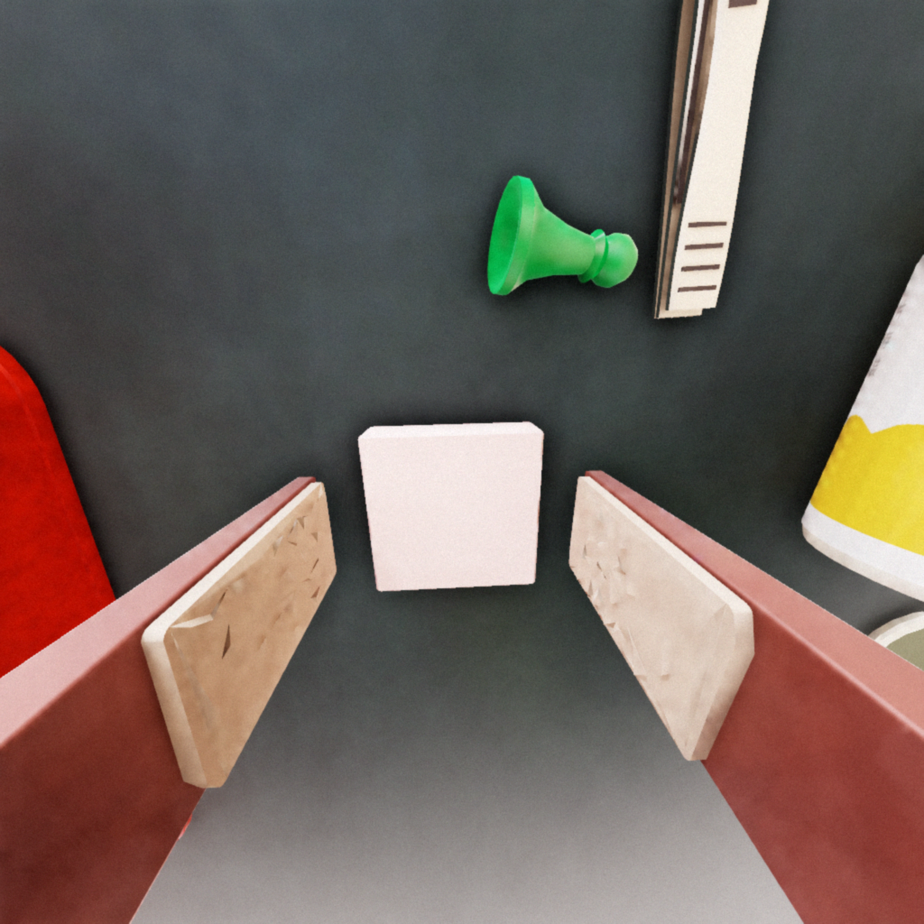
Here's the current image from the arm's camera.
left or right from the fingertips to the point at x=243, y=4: Left.
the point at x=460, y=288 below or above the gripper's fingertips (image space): Above.
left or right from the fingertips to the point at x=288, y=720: Left.
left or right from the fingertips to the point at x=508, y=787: Right.
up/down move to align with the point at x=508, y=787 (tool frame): Down: 12 cm.
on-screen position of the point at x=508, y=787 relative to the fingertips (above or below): Below.
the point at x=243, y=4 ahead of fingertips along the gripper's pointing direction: 1 cm.
